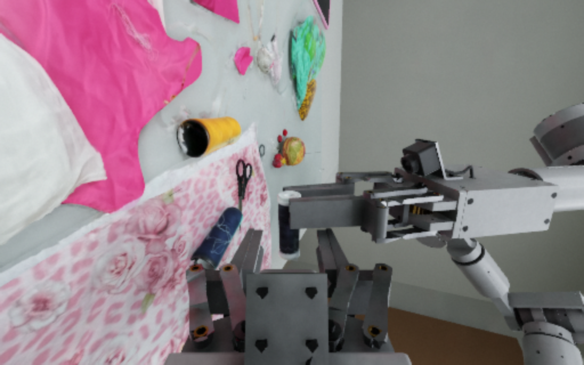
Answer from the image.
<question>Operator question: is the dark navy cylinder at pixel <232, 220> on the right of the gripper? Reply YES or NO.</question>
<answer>NO.</answer>
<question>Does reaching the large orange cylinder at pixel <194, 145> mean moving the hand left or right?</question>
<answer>Left.</answer>
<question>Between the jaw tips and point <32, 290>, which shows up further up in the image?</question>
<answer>The jaw tips.</answer>
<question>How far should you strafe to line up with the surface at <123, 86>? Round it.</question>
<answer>Left by 16 centimeters.</answer>
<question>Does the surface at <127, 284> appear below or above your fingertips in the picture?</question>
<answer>Below.</answer>
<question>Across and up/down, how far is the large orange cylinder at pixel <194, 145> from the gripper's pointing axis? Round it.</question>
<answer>Left by 13 centimeters, then up by 6 centimeters.</answer>
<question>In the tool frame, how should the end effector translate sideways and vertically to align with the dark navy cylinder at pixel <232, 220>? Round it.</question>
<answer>Left by 9 centimeters, then down by 6 centimeters.</answer>
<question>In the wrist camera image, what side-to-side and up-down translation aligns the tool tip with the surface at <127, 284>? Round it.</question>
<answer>Left by 18 centimeters, then down by 8 centimeters.</answer>
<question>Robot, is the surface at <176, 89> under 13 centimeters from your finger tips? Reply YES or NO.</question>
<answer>NO.</answer>
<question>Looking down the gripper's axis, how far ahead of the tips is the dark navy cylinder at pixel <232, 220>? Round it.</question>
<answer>About 18 centimeters.</answer>
